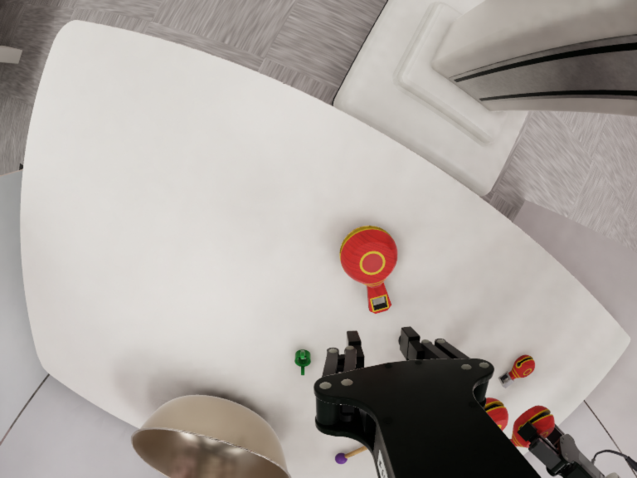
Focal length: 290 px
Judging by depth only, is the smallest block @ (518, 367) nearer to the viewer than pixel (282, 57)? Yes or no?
yes
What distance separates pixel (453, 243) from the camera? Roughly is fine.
Pixel (453, 243) sits about 27cm away.
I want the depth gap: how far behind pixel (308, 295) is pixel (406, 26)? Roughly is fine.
Pixel (406, 26) is 25cm farther back.
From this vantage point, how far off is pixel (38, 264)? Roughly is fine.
Maybe 26cm.
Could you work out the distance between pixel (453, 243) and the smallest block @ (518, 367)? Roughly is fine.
It comes to 25cm.
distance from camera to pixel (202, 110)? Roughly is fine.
Roughly 22cm from the viewpoint.
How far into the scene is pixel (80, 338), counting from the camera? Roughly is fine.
I'd estimate 31cm.
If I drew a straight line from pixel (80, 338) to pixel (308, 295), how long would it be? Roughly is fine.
36cm
